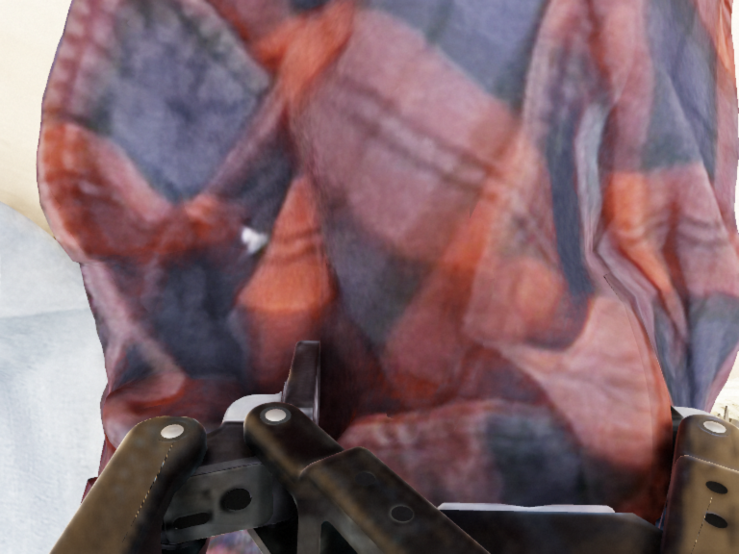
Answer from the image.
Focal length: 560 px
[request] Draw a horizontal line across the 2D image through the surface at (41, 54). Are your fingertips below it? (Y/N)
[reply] Y
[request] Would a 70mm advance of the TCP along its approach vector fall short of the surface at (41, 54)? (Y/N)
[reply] Y
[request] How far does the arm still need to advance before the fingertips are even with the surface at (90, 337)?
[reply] about 83mm
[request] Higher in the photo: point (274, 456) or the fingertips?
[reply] the fingertips
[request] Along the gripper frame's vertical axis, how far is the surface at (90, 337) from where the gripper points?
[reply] down by 25mm
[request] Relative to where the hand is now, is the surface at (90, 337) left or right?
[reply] left
